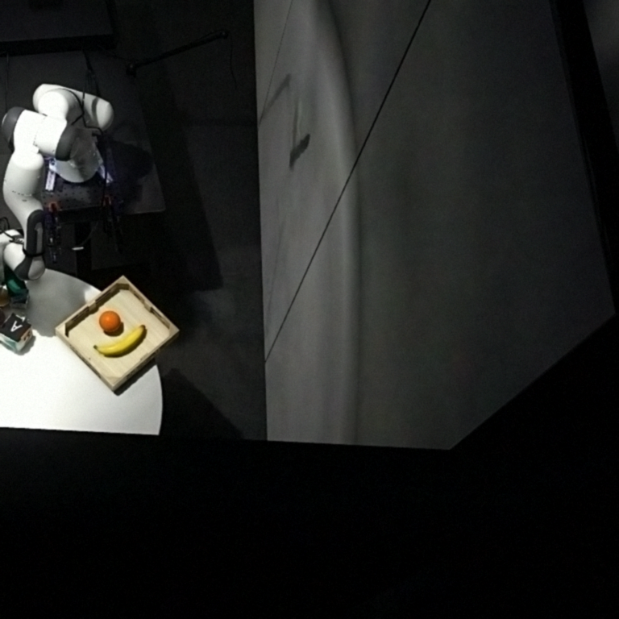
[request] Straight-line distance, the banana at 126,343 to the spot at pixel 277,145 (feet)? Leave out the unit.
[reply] 4
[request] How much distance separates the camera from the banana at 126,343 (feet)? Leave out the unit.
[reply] 10
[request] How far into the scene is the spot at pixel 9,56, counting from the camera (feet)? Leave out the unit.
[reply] 11
